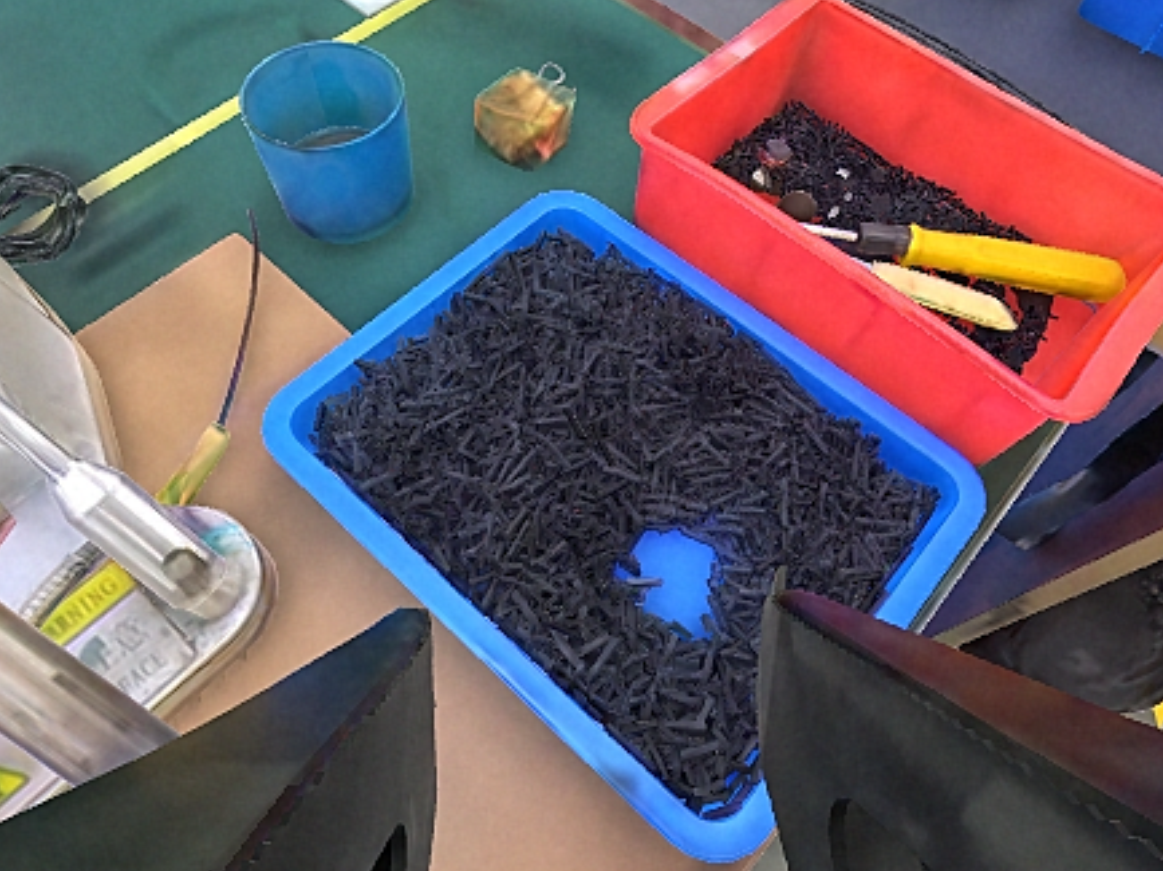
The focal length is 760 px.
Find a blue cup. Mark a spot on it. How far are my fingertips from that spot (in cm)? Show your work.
Where the fingertips would meet: at (598, 657), depth ≈ 7.2 cm
Blue cup: at (298, 97), depth ≈ 34.2 cm
Forward = object depth − fingertip depth = 34.2 − 7.2 = 27.0 cm
Right of the fingertips ≈ -11.6 cm
Down from the fingertips ≈ -17.6 cm
Distance = √(forward² + right² + down²) = √(27.0² + (-11.6)² + (-17.6)²) = 34.3 cm
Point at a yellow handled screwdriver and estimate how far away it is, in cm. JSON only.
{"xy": [944, 250], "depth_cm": 32.0}
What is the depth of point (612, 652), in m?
0.243
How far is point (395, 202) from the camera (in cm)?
34.1
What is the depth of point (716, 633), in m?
0.259
